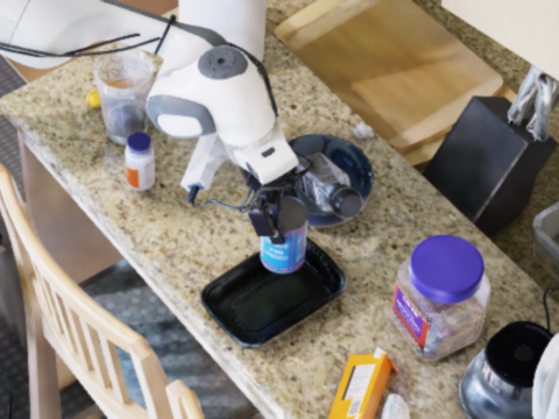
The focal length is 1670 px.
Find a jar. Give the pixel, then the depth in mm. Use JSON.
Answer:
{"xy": [430, 327], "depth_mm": 2585}

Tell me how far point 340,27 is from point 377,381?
0.889 metres

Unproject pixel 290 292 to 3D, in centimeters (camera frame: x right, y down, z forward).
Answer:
(1.8, 13.6, 273.3)

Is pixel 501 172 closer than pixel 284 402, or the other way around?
pixel 284 402

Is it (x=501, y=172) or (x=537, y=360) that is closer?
(x=537, y=360)

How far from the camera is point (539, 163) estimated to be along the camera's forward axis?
2905mm

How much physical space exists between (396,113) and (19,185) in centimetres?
129.4

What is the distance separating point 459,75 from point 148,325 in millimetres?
753

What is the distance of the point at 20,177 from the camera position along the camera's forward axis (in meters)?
4.082

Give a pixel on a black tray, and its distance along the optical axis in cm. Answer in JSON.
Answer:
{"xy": [271, 313], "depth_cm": 270.6}

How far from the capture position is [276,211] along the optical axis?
2552 mm

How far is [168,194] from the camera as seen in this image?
2.853m

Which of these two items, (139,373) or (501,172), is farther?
(501,172)

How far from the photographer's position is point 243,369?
2.647 metres

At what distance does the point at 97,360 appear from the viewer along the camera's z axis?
2.806 m

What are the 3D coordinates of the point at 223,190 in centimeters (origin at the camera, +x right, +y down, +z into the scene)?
(-9.7, -3.3, 286.4)

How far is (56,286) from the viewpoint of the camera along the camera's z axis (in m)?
2.667

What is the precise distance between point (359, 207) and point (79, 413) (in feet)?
3.539

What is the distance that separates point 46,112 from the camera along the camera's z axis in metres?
2.957
